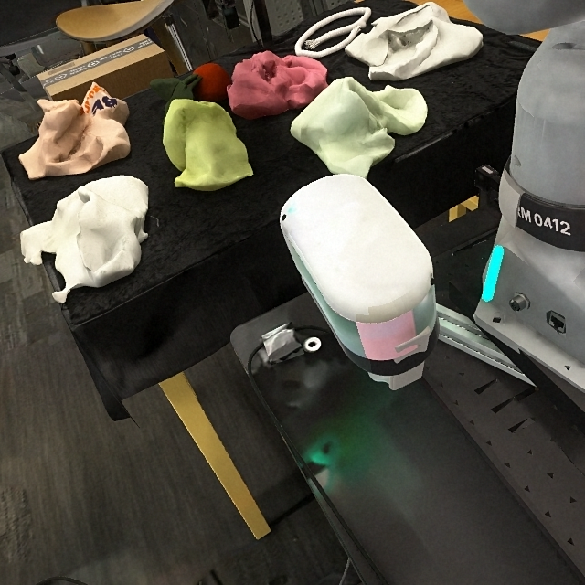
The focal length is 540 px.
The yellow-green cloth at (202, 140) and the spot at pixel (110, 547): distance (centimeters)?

Around 110.5 centimeters

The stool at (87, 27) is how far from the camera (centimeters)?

Around 192.7 centimeters

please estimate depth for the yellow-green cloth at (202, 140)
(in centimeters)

Around 82.3 centimeters

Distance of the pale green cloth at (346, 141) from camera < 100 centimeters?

Yep

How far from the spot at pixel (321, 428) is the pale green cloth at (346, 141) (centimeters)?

Around 44.6 centimeters

